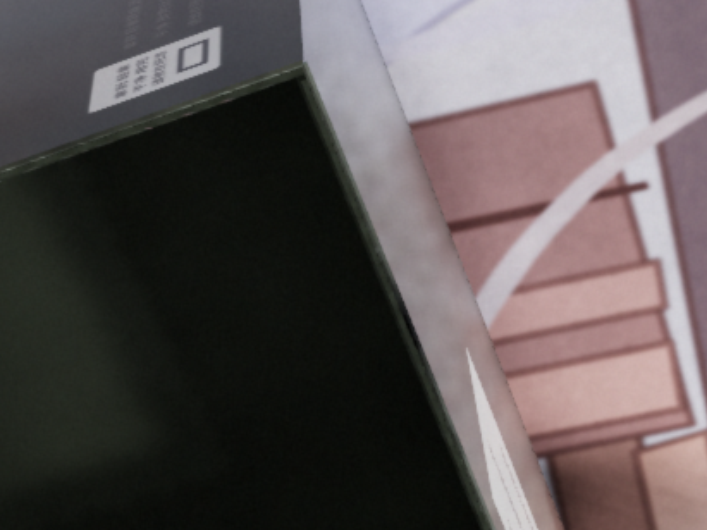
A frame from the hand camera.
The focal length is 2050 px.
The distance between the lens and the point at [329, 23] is 0.210 m.
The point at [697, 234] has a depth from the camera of 0.274 m.
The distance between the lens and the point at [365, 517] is 0.292 m.
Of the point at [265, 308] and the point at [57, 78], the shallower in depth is the point at [57, 78].
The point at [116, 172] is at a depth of 0.263 m.
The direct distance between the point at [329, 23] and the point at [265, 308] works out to 0.071 m.
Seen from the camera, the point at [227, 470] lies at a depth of 0.287 m.
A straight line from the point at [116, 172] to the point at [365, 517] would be 0.064 m long.
